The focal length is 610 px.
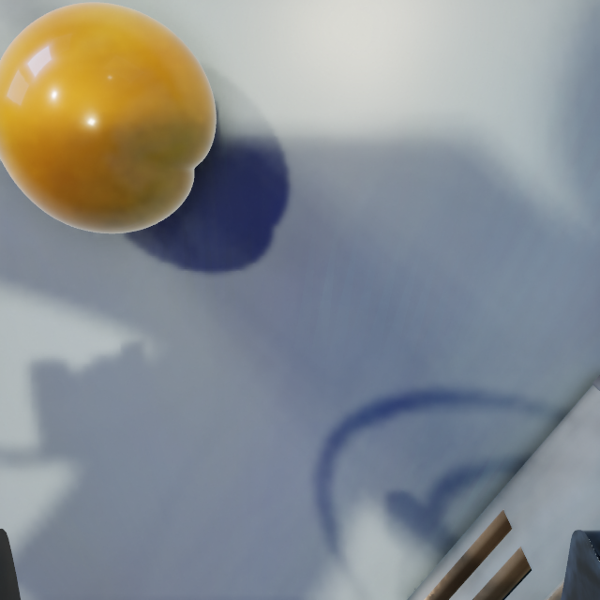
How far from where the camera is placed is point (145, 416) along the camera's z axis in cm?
22.9

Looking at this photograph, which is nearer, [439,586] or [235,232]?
[235,232]

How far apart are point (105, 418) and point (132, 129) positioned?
0.12 meters

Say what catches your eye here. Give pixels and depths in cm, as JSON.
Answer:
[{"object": "round fruit", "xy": [78, 82], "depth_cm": 14.2}]

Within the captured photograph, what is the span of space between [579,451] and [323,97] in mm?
146

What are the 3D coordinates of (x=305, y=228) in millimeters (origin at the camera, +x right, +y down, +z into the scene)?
(2, -24, 206)

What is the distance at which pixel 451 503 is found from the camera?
9.41 inches

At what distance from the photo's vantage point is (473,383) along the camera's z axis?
0.732 feet

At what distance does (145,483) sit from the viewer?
23.8cm

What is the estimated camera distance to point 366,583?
25.2 cm

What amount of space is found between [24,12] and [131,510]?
18.1 centimetres

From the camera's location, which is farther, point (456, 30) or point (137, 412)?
point (137, 412)

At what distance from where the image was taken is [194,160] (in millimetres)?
168

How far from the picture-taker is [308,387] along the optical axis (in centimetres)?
22.4

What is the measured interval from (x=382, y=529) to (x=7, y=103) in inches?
7.81

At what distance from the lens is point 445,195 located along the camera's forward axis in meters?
0.20

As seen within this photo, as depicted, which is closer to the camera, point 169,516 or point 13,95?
point 13,95

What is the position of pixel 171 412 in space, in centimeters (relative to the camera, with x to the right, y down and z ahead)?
(-4.8, 4.2, 22.8)
